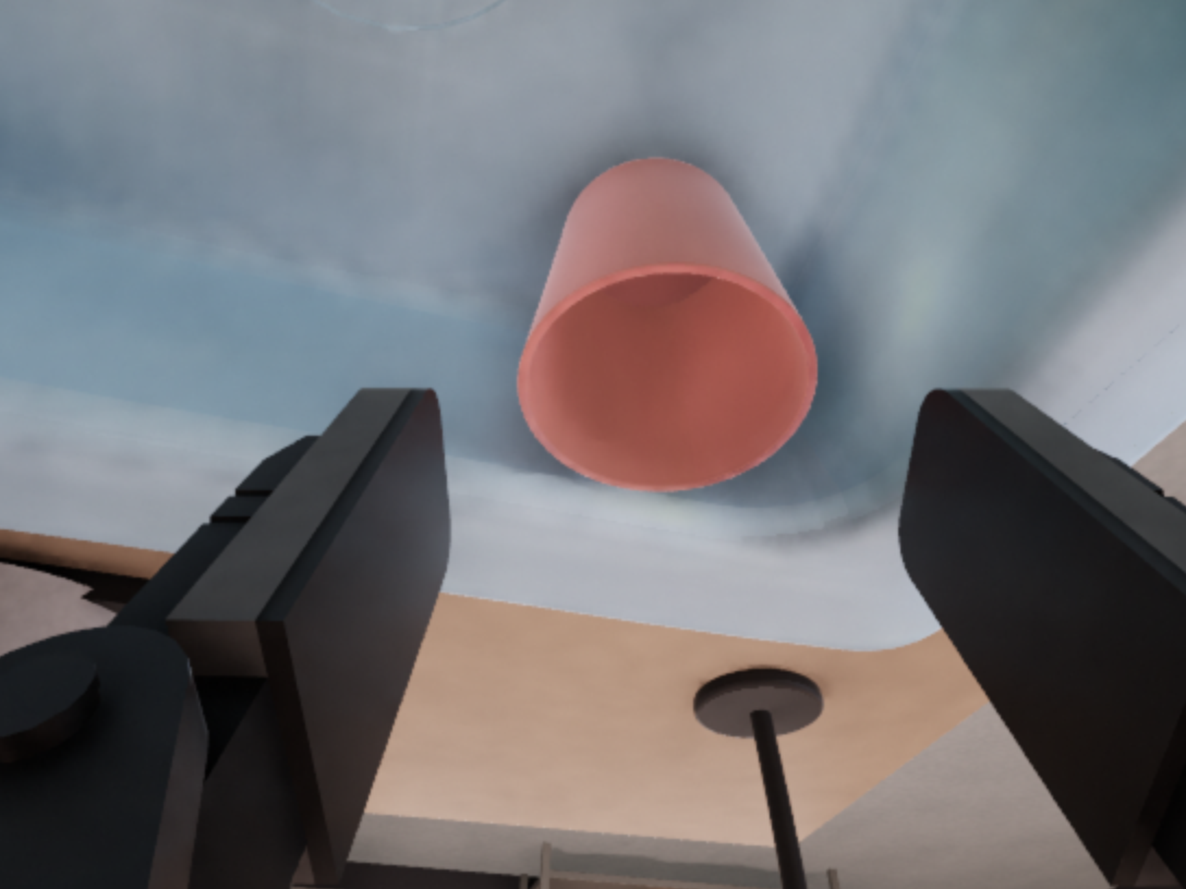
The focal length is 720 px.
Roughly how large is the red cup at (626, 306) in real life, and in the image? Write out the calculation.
True size ≈ 5.1 cm
Opposite edges: (571, 211), (728, 479)
Size in the image = √((728 - 571)² + (479 - 211)²) = 311 px
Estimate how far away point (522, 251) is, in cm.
14.5
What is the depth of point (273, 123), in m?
0.128
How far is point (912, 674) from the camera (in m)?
0.389
